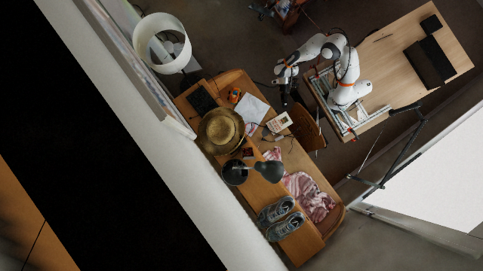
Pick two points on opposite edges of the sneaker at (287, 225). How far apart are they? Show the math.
Physical size: about 26.0 cm
Edges: (265, 238), (304, 216)
Size in the image = sqrt((304 - 265)^2 + (238 - 216)^2) = 45 px
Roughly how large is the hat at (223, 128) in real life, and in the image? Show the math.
Physical size: about 29.9 cm
Edges: (203, 148), (238, 114)
Size in the image = sqrt((238 - 203)^2 + (148 - 114)^2) = 49 px
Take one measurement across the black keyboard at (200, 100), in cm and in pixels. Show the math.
Physical size: about 15.9 cm
Edges: (193, 91), (209, 111)
Size in the image = sqrt((209 - 193)^2 + (111 - 91)^2) = 26 px
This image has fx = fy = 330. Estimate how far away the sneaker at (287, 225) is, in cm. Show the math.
Depth = focal length * physical size / size in the image = 330 * 26.0 / 45 = 190.7 cm
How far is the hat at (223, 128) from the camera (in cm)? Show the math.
Depth = focal length * physical size / size in the image = 330 * 29.9 / 49 = 201.4 cm
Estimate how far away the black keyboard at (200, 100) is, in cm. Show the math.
Depth = focal length * physical size / size in the image = 330 * 15.9 / 26 = 201.8 cm
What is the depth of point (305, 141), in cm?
270.0
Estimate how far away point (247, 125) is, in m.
2.451
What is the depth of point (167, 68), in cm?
203.4
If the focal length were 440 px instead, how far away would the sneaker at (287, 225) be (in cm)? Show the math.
Depth = focal length * physical size / size in the image = 440 * 26.0 / 45 = 254.2 cm
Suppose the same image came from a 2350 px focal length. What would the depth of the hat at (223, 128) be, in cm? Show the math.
Depth = focal length * physical size / size in the image = 2350 * 29.9 / 49 = 1434.0 cm
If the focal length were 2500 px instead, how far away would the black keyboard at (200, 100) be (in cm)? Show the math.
Depth = focal length * physical size / size in the image = 2500 * 15.9 / 26 = 1528.8 cm
